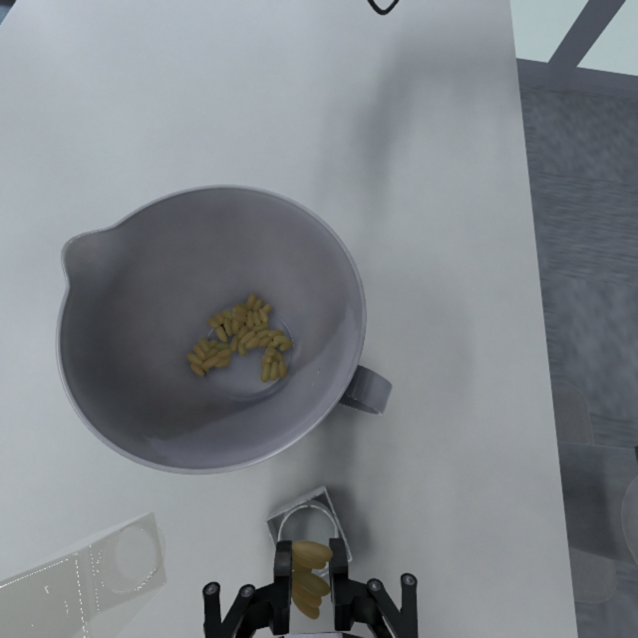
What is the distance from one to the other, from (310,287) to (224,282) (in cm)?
9.3

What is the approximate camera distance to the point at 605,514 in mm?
484

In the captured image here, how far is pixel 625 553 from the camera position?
47.6cm

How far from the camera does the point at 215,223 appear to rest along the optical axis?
287mm

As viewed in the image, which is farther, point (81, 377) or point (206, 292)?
point (206, 292)

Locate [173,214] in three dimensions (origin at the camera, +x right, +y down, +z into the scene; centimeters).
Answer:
(-11.7, -8.4, 26.3)

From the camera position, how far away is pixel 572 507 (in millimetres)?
515

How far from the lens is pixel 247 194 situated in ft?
0.852

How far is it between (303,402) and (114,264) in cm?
18.9

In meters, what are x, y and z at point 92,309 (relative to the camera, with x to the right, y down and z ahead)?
(-0.168, -0.007, 0.241)

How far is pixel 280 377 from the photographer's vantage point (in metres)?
0.334

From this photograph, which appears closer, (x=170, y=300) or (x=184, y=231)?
(x=184, y=231)

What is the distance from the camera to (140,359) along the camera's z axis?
11.28 inches

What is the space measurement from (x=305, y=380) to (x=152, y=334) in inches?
5.89

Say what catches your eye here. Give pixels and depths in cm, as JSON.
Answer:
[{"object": "grey mixing bowl", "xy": [149, 302], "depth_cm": 29.9}, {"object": "raisin", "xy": [318, 552], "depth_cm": 15.5}]

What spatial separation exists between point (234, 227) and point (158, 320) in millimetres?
114

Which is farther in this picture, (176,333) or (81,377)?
(176,333)

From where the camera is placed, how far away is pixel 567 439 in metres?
0.787
